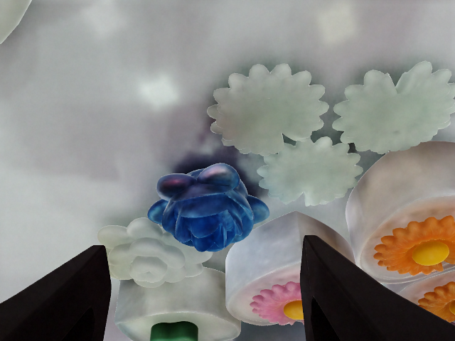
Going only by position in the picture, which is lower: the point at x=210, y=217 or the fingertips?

The fingertips

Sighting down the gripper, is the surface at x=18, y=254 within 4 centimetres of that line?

No

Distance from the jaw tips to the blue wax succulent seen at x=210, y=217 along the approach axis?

1.5 centimetres

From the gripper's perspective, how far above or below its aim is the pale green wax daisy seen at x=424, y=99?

Up by 3.6 centimetres

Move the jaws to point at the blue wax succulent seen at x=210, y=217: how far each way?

Right by 0.1 centimetres, then up by 0.2 centimetres

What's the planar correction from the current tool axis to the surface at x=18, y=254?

Left by 6.8 centimetres, then down by 3.2 centimetres

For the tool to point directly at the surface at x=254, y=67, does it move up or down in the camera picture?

Up

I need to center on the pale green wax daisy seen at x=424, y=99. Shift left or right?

Right

